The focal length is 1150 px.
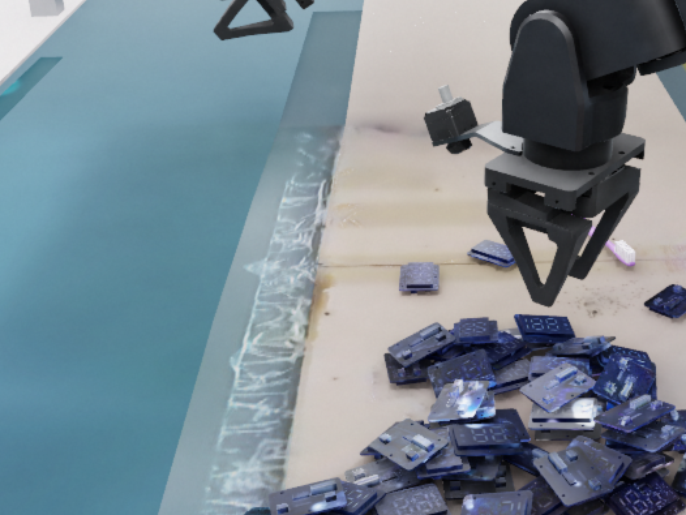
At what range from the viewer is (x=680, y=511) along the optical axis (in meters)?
0.689

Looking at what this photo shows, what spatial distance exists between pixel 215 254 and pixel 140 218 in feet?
0.390

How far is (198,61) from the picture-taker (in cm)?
157.6

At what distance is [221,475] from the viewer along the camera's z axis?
29.89 inches

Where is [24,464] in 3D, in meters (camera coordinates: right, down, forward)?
(-0.209, 0.136, 0.793)

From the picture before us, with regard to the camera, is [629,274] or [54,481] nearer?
[54,481]

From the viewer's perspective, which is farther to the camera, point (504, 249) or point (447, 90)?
point (504, 249)

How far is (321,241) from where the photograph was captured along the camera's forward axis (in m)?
1.052

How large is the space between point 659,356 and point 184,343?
36.5 cm

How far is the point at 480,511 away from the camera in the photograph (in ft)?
2.252

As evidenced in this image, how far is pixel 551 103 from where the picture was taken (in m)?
0.673

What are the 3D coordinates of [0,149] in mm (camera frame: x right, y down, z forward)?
(-378, -121, 1318)

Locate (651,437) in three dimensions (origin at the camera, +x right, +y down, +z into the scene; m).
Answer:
(0.189, 0.111, 0.700)

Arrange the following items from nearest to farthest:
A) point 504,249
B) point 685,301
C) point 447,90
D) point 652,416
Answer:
point 652,416 → point 447,90 → point 685,301 → point 504,249

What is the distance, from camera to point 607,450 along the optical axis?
711 mm

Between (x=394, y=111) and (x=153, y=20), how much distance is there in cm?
58.5

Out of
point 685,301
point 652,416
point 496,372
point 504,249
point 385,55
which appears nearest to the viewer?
point 652,416

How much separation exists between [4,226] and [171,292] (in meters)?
0.233

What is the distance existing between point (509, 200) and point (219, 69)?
89.4cm

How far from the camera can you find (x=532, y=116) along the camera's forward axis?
26.99 inches

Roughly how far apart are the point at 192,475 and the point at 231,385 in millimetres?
103

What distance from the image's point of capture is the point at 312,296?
37.89 inches

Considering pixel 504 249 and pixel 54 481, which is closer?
pixel 54 481
